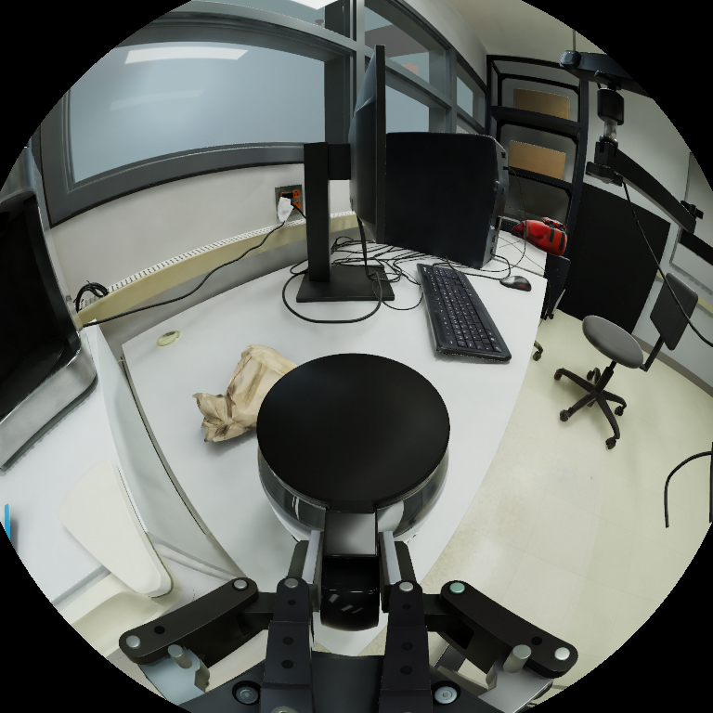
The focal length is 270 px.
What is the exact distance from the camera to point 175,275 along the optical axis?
0.54m

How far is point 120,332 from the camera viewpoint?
20.10 inches

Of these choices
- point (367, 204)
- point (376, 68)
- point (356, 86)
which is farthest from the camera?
point (356, 86)

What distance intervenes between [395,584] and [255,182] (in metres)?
0.88

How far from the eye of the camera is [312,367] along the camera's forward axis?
201 mm

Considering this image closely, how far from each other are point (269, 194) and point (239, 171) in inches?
5.24

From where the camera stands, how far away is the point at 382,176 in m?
0.34

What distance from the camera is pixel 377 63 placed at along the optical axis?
217 mm

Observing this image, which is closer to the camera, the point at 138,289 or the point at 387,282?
the point at 138,289

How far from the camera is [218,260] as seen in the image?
0.61 m

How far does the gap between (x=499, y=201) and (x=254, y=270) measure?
87.4 centimetres

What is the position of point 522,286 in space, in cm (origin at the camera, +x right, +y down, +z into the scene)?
(53.3, -22.5, 73.8)

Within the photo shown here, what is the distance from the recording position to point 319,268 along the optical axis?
2.217ft

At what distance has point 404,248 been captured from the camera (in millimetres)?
1027

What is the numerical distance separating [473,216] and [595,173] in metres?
0.73

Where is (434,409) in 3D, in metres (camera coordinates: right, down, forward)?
(0.051, 0.035, 0.168)

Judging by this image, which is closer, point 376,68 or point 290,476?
point 290,476
